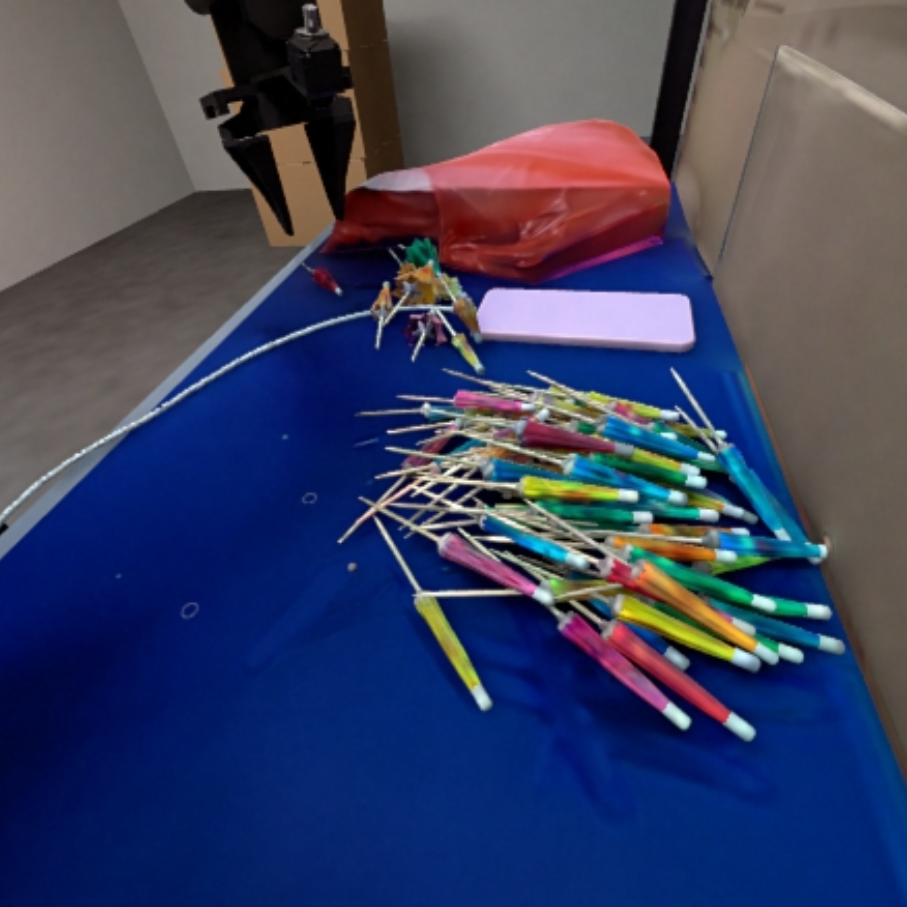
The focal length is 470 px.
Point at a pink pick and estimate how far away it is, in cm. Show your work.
Position in the image: (452, 547)
Opposite edges: (375, 508), (556, 599)
Size in pixels = √((556 - 375)² + (599 - 508)²) = 203 px
Real size ≈ 9.2 cm
Distance from the camera = focal length × real size / size in pixels = 470 × 9.2 / 203 = 21.3 cm
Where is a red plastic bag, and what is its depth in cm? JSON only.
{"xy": [524, 212], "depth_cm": 44.5}
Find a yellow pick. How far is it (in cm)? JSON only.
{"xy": [427, 603], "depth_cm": 19.8}
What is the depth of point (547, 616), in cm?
19.7
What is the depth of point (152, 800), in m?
0.165
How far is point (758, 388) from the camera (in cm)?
27.4
